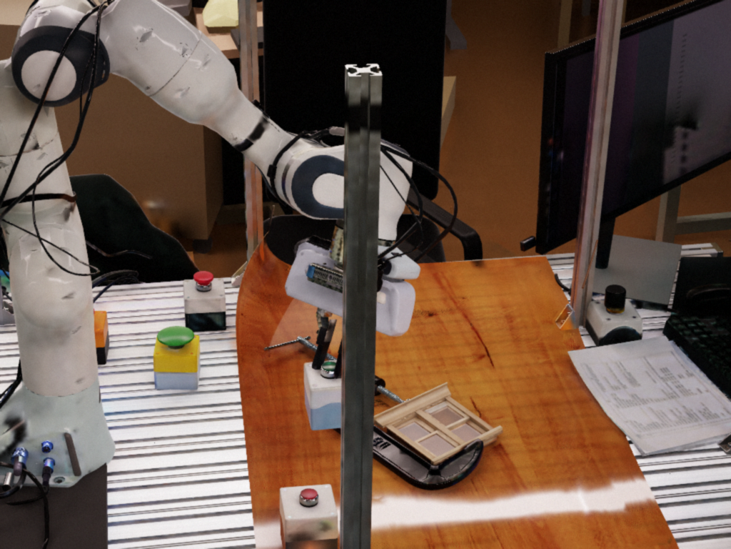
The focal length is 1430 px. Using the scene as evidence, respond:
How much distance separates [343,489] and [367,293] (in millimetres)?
231

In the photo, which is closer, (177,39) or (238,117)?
(177,39)

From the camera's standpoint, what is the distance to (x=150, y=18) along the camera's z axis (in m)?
1.812

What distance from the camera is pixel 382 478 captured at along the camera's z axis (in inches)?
85.48

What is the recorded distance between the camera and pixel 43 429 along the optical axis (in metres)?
2.085

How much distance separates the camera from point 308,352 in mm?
2476

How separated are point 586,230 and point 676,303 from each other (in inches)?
11.61

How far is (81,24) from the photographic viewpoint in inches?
69.94

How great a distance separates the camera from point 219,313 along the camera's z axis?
2.516 m

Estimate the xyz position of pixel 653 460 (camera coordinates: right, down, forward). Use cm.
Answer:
(44.9, 29.0, 222.4)

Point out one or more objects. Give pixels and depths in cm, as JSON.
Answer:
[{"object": "yellow box", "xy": [183, 347], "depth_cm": 236.1}, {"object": "white printed papers", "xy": [658, 409], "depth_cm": 233.3}]

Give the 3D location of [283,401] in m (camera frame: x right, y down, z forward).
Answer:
(-0.134, 0.208, 2.346)

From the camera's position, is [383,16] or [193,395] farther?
[383,16]

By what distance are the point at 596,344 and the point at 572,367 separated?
8.6 cm

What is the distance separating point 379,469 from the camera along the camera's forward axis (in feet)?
7.189

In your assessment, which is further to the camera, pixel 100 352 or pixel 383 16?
pixel 383 16

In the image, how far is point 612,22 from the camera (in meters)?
2.284

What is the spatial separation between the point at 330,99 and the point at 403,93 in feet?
0.564
